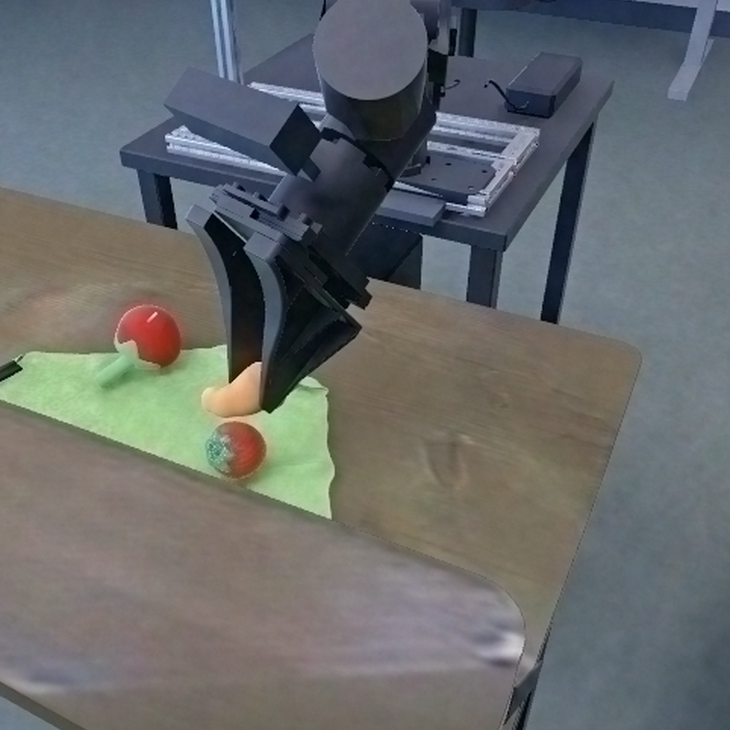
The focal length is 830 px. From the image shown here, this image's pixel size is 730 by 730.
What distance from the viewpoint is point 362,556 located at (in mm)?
370

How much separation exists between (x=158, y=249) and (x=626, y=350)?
459mm

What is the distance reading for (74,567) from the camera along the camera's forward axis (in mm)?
364

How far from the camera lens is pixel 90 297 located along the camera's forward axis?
30.30 inches

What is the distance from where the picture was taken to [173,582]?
0.358 metres

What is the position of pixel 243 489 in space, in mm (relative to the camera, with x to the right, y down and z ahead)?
(-59, 61, 402)

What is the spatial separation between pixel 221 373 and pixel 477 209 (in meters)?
0.323

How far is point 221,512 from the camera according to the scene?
390mm

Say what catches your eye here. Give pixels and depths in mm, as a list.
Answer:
- red strawberry (243, 453): 558 mm
- croissant (247, 382): 523 mm
- red toy tomato (147, 332): 647 mm

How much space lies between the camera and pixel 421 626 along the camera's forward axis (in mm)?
340

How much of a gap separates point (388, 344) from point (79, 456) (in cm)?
34.2

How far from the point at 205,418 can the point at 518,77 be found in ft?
2.162

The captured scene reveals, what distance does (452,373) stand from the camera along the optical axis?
2.234 feet

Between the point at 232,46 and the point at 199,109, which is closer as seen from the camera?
the point at 199,109

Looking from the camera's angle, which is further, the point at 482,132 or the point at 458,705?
the point at 482,132

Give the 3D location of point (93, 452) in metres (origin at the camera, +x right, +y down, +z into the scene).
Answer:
(-0.139, 0.045, 0.423)

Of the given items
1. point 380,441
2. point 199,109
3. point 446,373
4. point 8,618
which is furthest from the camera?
point 446,373

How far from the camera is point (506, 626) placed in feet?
1.117
